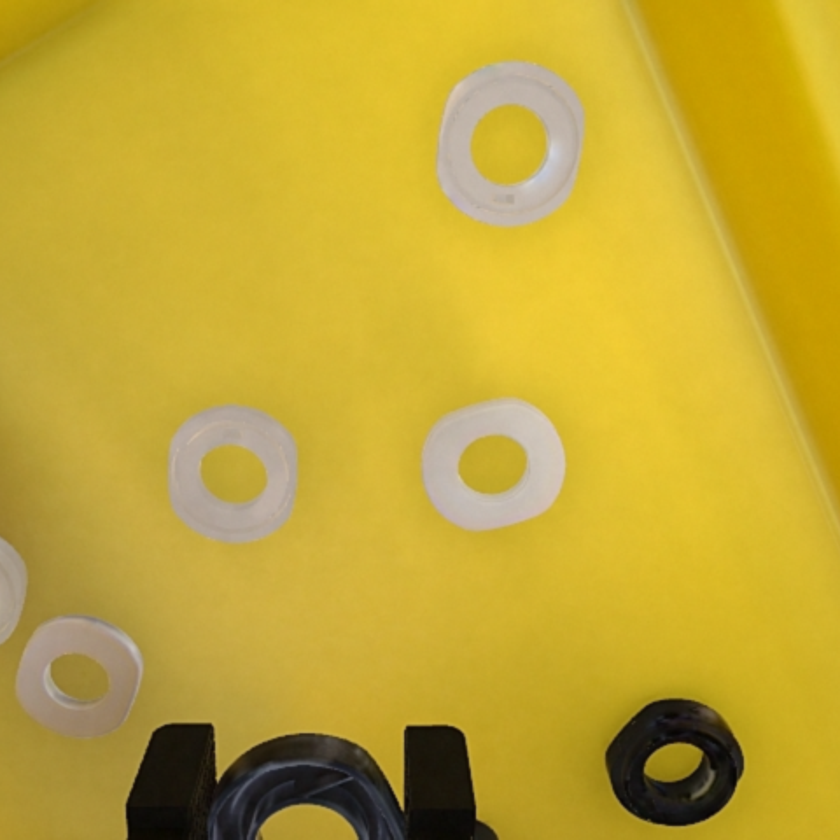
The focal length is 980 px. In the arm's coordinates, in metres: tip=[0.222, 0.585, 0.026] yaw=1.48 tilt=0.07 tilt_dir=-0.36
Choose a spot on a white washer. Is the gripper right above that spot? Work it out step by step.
White washer: pixel (536, 447)
Where the gripper would land: (337, 564)
Gap right in the picture ≈ 0.037 m
Gap up in the picture ≈ 0.027 m
Picture right, in the arm's axes = (cos(yaw), sin(yaw)) = (cos(1.48), sin(1.48)) = (0.091, 0.996)
Picture up, in the arm's axes = (-sin(yaw), cos(yaw)) = (-0.996, 0.091)
Move = gap right * picture right + gap up * picture up = 0.037 * (0.091, 0.996) + 0.027 * (-0.996, 0.091) = (-0.024, 0.039) m
Goal = tip + move = (0.222, 0.585) + (-0.024, 0.039) = (0.198, 0.624) m
Length of the move = sqrt((-0.024)^2 + 0.039^2) = 0.046 m
Lined up (within 0.02 m)? 0.046 >= 0.02, so no
